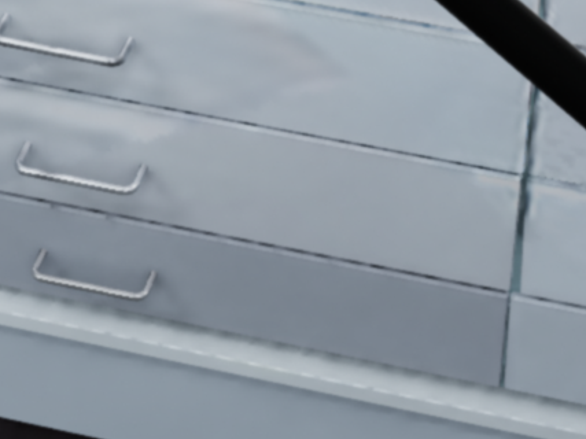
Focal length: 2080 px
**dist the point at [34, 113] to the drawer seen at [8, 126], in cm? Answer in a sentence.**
I get 4 centimeters.

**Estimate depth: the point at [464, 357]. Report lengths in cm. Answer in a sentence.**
The depth is 187 centimeters.

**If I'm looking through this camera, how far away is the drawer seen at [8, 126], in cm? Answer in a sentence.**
That's 181 centimeters.

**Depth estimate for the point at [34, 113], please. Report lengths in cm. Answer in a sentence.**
Its depth is about 179 centimeters.

